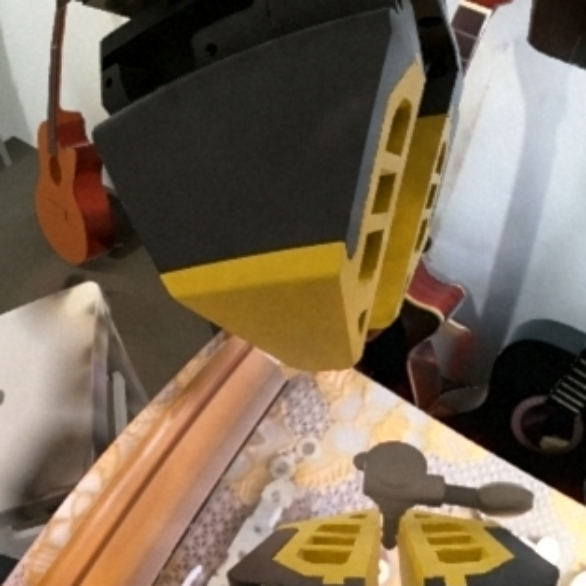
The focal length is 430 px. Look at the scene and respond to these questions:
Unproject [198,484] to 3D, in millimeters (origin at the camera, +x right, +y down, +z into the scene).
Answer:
(-49, 90, 192)

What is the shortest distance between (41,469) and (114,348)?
0.287 metres

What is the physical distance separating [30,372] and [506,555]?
0.653m

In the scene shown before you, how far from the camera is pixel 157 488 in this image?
187 mm

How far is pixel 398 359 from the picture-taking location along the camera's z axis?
712mm

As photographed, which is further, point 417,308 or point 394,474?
point 417,308

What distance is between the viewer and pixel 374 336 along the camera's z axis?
2.377ft

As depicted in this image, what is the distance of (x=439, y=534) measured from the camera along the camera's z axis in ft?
0.278

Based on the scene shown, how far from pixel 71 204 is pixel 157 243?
129.5 cm

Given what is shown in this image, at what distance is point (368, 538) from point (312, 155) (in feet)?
0.266

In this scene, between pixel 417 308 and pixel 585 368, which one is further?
pixel 417 308

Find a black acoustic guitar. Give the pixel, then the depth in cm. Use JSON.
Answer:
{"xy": [534, 381], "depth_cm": 55.4}

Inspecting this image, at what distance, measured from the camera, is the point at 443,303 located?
0.629 meters

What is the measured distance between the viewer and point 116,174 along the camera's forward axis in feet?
0.248

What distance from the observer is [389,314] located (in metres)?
0.118

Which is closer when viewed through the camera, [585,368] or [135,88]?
[135,88]

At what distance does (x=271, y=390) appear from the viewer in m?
0.229

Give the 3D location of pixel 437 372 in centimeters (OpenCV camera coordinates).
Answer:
(27.2, 14.8, 77.1)
